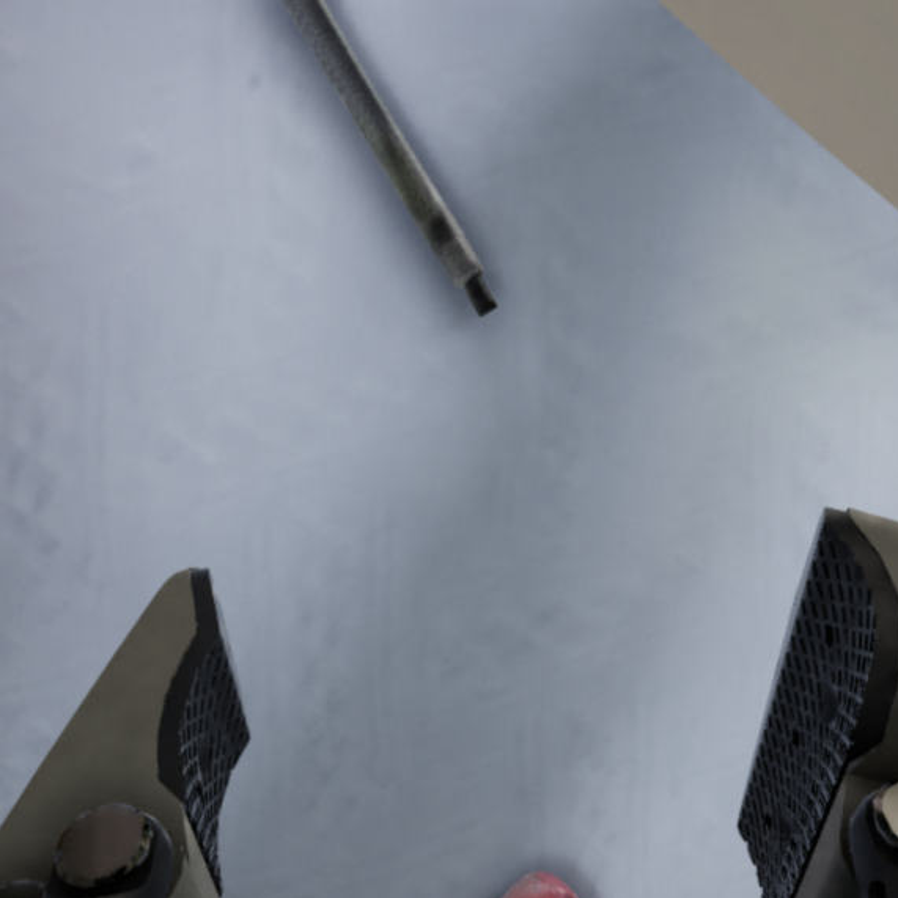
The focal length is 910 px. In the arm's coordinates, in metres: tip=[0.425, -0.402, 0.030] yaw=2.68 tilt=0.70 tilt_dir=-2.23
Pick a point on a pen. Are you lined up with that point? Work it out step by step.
Pen: pixel (331, 38)
Going straight down, the gripper lands at: (434, 529)
Gap right in the picture ≈ -0.027 m
Gap up in the picture ≈ 0.128 m
Picture right, in the arm's axes = (cos(yaw), sin(yaw)) = (cos(2.68), sin(2.68)) = (-0.895, 0.445)
Picture up, in the arm's axes = (-sin(yaw), cos(yaw)) = (-0.445, -0.895)
Move = gap right * picture right + gap up * picture up = -0.027 * (-0.895, 0.445) + 0.128 * (-0.445, -0.895) = (-0.033, -0.127) m
Target = tip + move = (0.425, -0.402) + (-0.033, -0.127) = (0.392, -0.529) m
Length of the move = sqrt((-0.033)^2 + (-0.127)^2) = 0.131 m
Lined up (within 0.02 m)? 0.131 >= 0.02, so no
